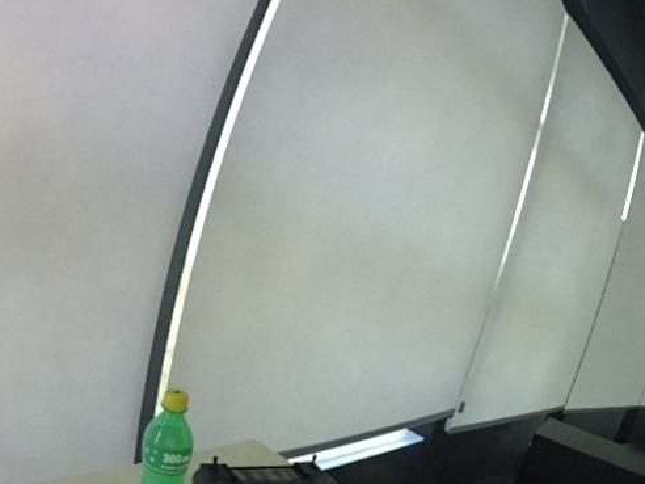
Estimate the distance from the camera to the green bottle at (x=171, y=458). In centimeters, please.
Answer:
48.6cm.
Is pixel (x=241, y=479) or is pixel (x=209, y=156) the farther one from the camera?
Answer:
Pixel (x=209, y=156).
Tell me which of pixel (x=169, y=293) and pixel (x=154, y=449) sits nearer to the lens.
Answer:
Pixel (x=154, y=449).
Work out how far pixel (x=383, y=480) is from the camera's viewpoint. In centimeters, please.
Answer:
177.5cm.
What distance is pixel (x=342, y=482) from the camera at, in centimeters?
Answer:
156.5cm.
What's the depth to pixel (x=148, y=450), in centimeters?
Answer:
48.7cm.
Measure pixel (x=154, y=449) to the green bottle at (x=171, y=458), straight line. In centimeters, please.
Answer:
2.2cm.
